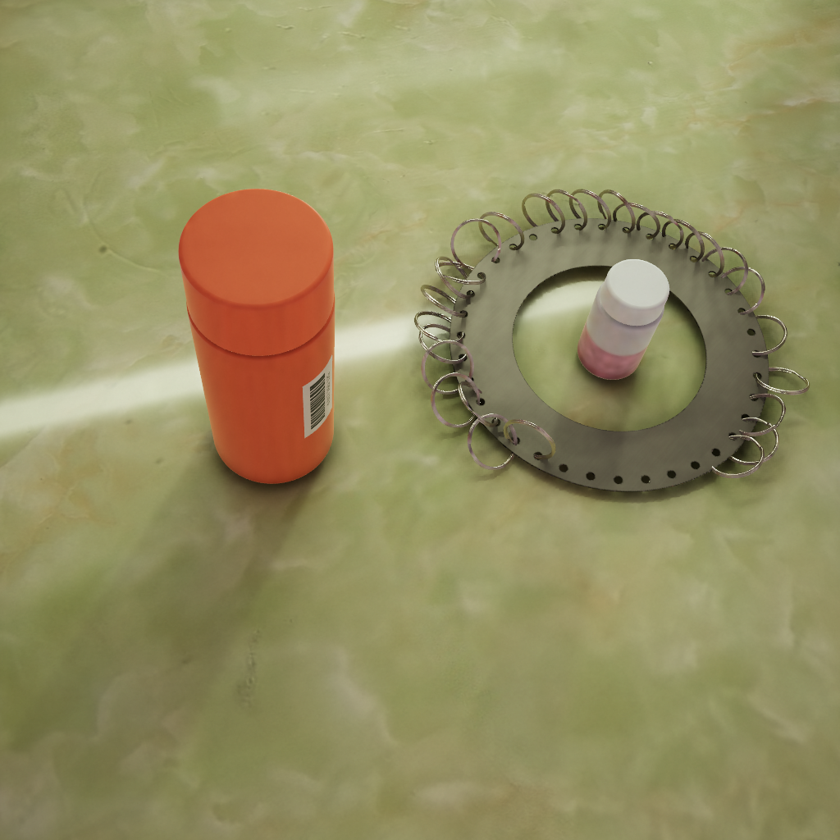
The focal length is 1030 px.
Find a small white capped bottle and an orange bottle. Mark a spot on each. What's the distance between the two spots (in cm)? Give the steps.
Small white capped bottle: at (605, 335), depth ≈ 41.9 cm
Orange bottle: at (288, 411), depth ≈ 35.9 cm
Gap in the image plane ≈ 12.6 cm
Depth gap = 41.9 - 35.9 = 6.0 cm
Straight-line distance = sqrt(gap in the image plane^2 + depth gap^2) = sqrt(12.6^2 + 6.0^2) = 14.0 cm
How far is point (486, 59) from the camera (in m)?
0.54
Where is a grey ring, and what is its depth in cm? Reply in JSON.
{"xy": [517, 396], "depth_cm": 43.2}
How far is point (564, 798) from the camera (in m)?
0.36
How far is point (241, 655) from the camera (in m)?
0.37
